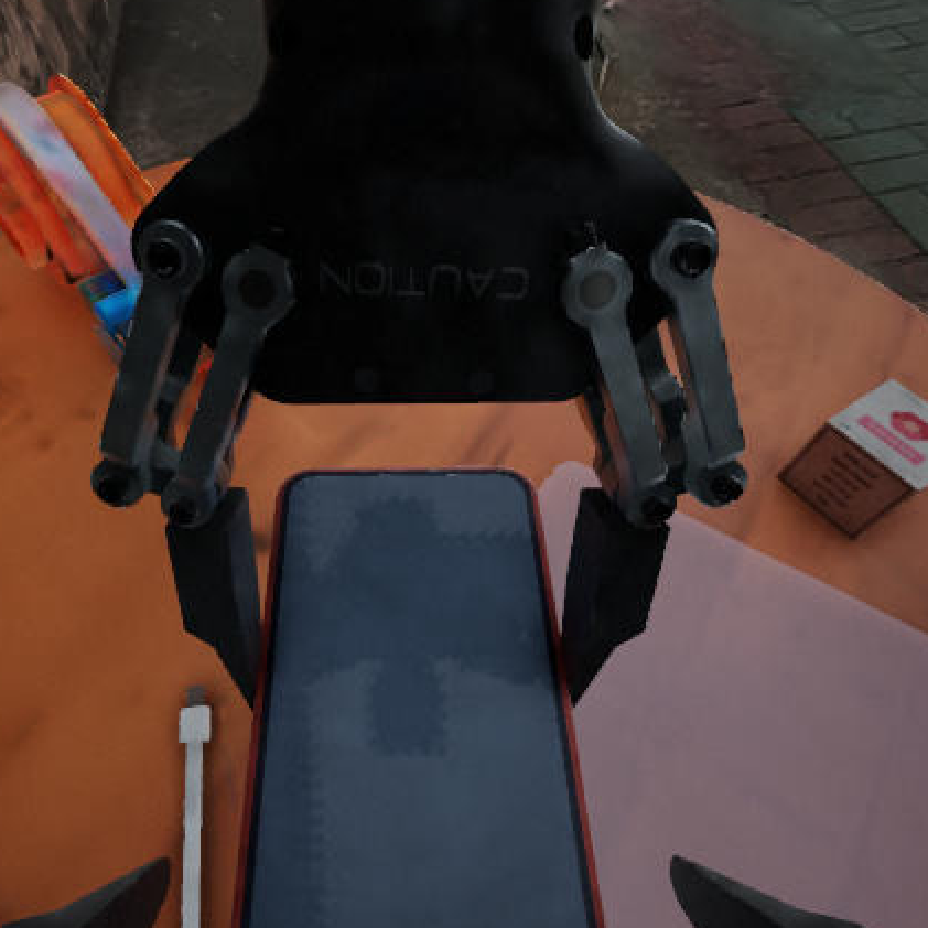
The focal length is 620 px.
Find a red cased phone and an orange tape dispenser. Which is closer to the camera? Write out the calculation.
Red cased phone: at (415, 735), depth ≈ 14.7 cm
Orange tape dispenser: at (25, 148), depth ≈ 27.9 cm
Comparison: 14.7 < 27.9
Closer to the camera: red cased phone
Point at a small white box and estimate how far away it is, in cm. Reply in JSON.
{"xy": [873, 470], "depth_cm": 25.5}
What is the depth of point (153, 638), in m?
0.255
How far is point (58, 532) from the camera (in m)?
0.280
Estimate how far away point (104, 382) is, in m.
0.327
